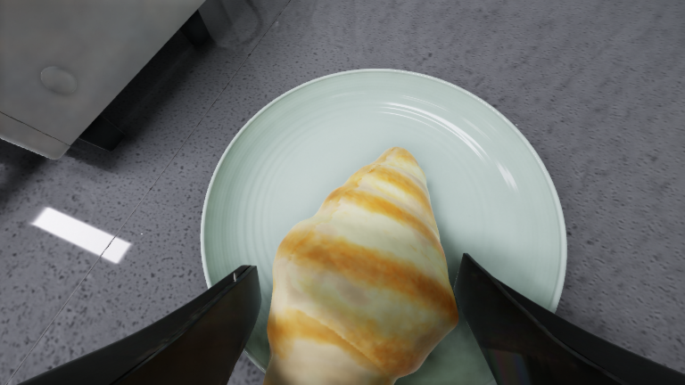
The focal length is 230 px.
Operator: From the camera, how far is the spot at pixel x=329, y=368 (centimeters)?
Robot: 7.5 centimeters.
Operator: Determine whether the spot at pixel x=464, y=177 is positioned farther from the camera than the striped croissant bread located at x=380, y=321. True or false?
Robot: True.
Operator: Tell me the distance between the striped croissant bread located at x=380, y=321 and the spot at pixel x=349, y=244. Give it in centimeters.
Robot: 2.7 centimeters.
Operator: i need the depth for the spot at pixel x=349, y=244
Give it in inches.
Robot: 3.3 inches.
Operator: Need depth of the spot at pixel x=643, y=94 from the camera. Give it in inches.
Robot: 6.8 inches.
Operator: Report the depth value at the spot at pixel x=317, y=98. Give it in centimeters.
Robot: 17.2 centimeters.
